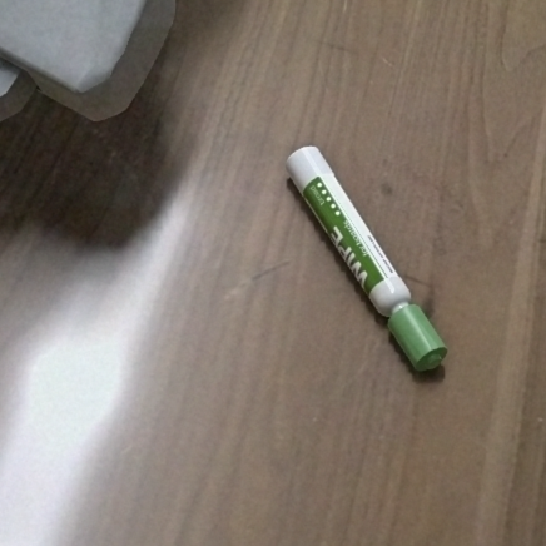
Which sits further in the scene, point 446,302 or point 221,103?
point 221,103

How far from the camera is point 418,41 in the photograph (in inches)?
29.36

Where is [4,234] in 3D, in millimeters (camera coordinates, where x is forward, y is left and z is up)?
(621, 117, 17)

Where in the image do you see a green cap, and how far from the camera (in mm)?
(423,334), 602 mm

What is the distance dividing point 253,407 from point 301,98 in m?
0.188

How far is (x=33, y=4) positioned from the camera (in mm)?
574

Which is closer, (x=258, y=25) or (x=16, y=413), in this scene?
(x=16, y=413)

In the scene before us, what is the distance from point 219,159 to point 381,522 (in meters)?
0.201

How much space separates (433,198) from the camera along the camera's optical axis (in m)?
0.676

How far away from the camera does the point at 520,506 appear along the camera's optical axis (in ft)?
1.884

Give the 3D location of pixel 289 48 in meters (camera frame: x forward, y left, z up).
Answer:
(0.726, -0.009, 0.116)

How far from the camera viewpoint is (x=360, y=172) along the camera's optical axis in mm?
679

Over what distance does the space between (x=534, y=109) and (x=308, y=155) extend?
143 millimetres

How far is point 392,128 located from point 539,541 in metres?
0.232

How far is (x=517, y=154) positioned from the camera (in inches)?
27.72

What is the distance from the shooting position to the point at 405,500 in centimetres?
56.8

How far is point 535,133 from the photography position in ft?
2.349

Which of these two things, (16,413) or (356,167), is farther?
(356,167)
